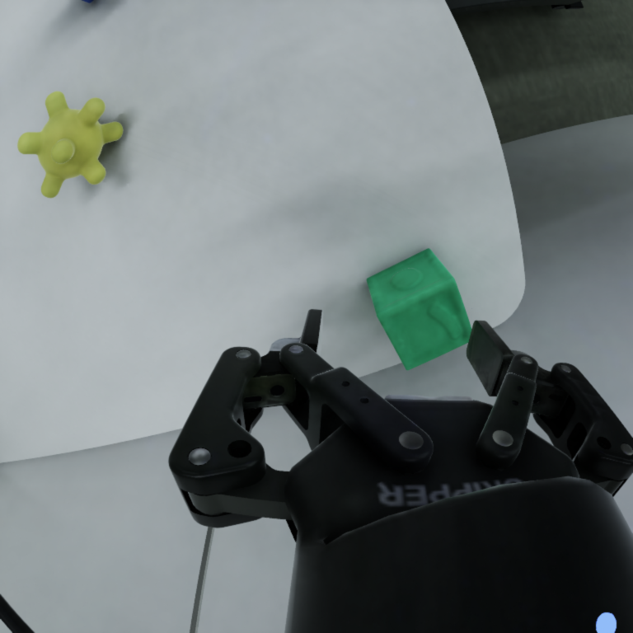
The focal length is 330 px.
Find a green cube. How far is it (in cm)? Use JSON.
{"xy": [423, 309], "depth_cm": 19.7}
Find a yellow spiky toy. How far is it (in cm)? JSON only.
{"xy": [72, 144], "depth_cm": 13.5}
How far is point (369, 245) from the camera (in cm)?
23.0
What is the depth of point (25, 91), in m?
0.145
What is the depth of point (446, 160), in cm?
19.5
